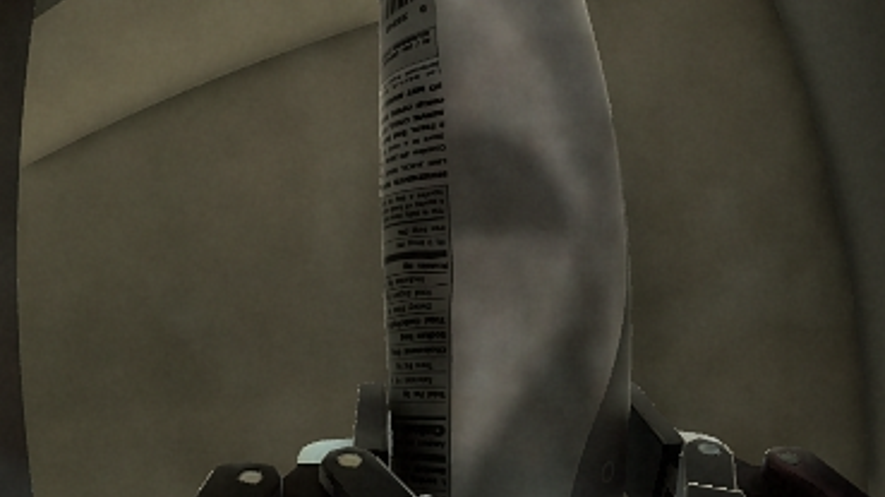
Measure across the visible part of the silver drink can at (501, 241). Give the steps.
Real size ~ 5.6 cm
Edge pixels: (381, 243), (627, 239)
Apparent size = sqrt((627 - 381)**2 + (243 - 239)**2) = 246 px
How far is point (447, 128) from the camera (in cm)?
13.6
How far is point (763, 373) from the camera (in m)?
0.18
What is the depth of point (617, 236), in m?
0.13
